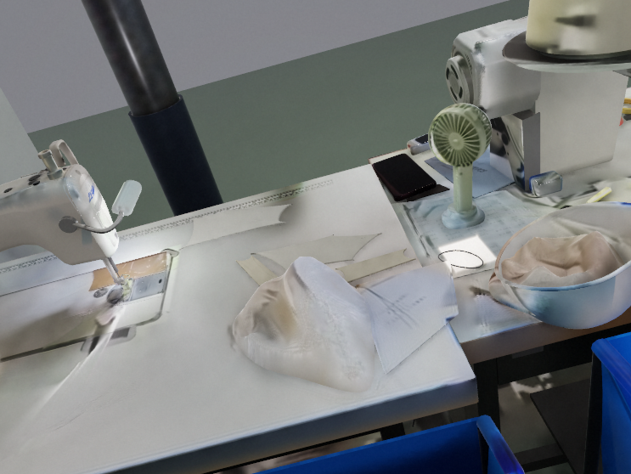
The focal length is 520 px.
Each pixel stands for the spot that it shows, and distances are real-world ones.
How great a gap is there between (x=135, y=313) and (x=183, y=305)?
0.250 ft

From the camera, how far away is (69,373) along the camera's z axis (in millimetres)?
701

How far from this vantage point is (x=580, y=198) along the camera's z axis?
783mm

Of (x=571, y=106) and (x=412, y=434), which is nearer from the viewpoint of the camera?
(x=412, y=434)

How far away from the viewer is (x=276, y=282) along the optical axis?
687 mm

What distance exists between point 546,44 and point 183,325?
21.85 inches

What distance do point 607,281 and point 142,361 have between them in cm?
55.7

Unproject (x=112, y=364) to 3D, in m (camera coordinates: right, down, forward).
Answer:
(-0.270, 0.170, 0.695)

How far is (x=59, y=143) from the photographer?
2.410ft

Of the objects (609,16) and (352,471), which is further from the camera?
(352,471)

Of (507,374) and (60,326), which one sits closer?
(60,326)

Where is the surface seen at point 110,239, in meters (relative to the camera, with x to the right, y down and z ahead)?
(-0.299, 0.004, 0.763)

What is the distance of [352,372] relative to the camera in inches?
22.43

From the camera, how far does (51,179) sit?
2.277ft

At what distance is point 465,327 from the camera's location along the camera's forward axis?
0.627 metres

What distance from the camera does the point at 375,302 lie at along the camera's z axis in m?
0.670

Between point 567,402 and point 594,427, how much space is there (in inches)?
25.60

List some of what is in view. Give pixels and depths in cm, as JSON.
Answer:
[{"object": "white fabric panel", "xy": [216, 222], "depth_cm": 94.5}, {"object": "green handheld fan", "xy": [450, 144], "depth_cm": 71.7}, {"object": "paper sheet", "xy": [398, 298], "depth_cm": 66.6}, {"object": "white sewing machine", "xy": [77, 224], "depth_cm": 70.5}, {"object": "power bank", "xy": [413, 149], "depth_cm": 101.1}]
